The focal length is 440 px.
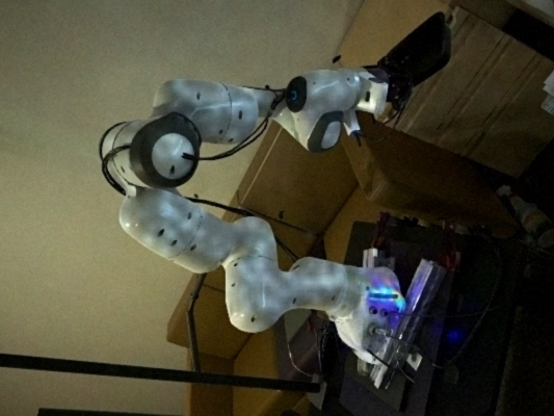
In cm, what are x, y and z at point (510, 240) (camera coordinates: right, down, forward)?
(45.2, 6.3, 82.8)

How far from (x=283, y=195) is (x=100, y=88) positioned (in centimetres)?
88.4

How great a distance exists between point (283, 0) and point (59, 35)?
2.765ft

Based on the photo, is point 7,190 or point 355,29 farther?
point 7,190

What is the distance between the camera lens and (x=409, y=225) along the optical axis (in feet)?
3.905

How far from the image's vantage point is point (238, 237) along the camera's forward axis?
83.1 cm

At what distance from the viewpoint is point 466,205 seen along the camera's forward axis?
1.472m

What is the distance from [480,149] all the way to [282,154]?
2.617 ft

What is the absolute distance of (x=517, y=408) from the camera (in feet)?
4.885

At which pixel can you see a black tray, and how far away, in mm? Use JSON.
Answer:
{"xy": [425, 55], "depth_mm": 1068}

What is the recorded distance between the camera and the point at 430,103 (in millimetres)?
1360

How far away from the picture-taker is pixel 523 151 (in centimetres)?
154.2

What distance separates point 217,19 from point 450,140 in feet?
3.209

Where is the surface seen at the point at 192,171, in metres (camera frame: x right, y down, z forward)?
(-0.130, -0.057, 0.680)

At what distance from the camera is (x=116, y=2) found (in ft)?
5.246

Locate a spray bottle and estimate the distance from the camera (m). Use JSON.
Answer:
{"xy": [530, 222], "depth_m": 1.528}

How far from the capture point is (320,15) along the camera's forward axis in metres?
1.718

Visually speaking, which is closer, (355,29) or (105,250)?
(355,29)

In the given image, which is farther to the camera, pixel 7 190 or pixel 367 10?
pixel 7 190
